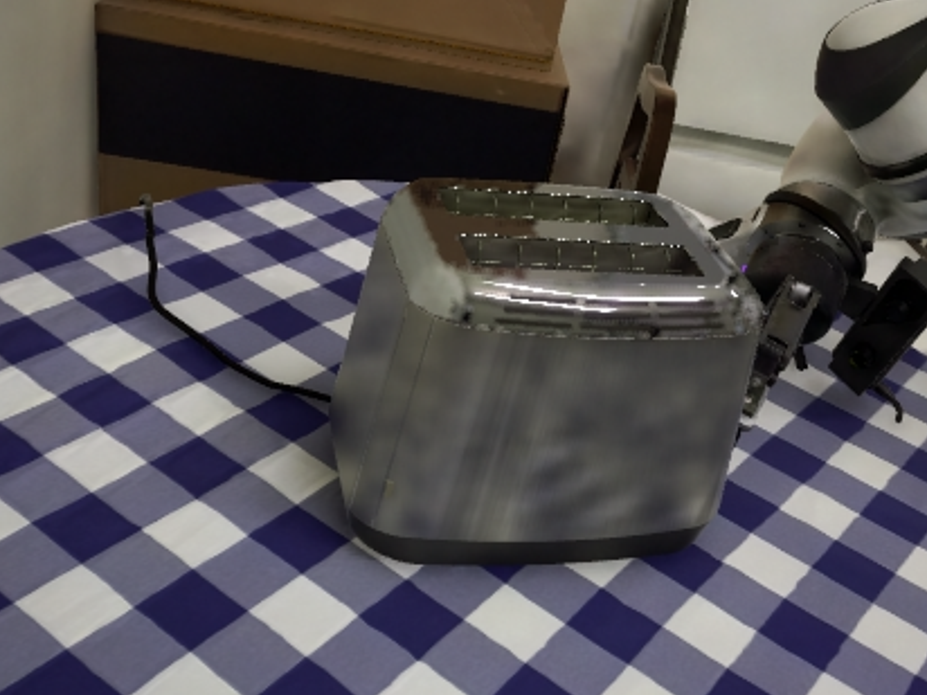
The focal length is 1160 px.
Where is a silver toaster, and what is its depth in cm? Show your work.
Pixel: (482, 446)
Endpoints: (342, 363), (744, 394)
Apparent size = sqrt((744 - 342)^2 + (394 - 363)^2) = 403 px
Real size: about 24.0 cm
Distance = focal length * real size / apparent size = 1160 * 24.0 / 403 = 69.1 cm
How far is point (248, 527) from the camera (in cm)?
67.7
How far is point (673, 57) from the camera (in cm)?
170.8
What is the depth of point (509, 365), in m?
0.61
